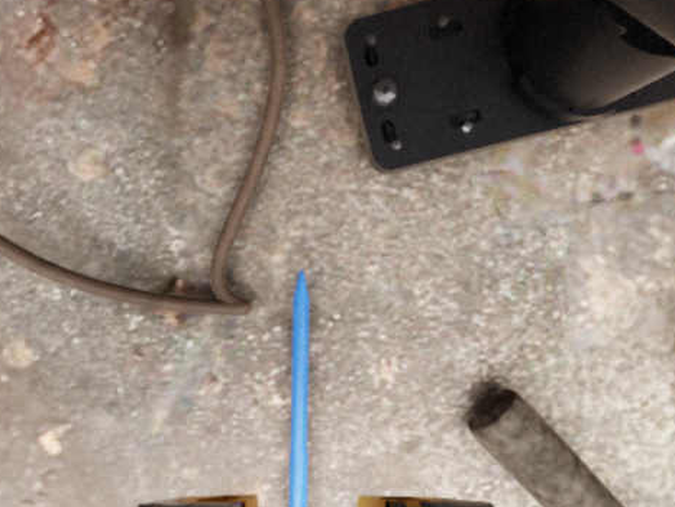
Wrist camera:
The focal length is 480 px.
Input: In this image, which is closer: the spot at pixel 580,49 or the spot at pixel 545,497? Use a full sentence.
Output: Depth-wise, of the spot at pixel 580,49 and the spot at pixel 545,497, the nearer is the spot at pixel 580,49.
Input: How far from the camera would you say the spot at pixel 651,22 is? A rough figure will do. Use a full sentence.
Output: The spot at pixel 651,22 appears at a camera distance of 5 inches.
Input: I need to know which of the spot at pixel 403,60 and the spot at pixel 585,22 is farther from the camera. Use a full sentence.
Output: Of the pair the spot at pixel 403,60 and the spot at pixel 585,22, the one farther out is the spot at pixel 403,60.
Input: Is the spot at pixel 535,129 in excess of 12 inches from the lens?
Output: no
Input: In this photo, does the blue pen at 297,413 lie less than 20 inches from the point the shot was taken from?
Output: yes
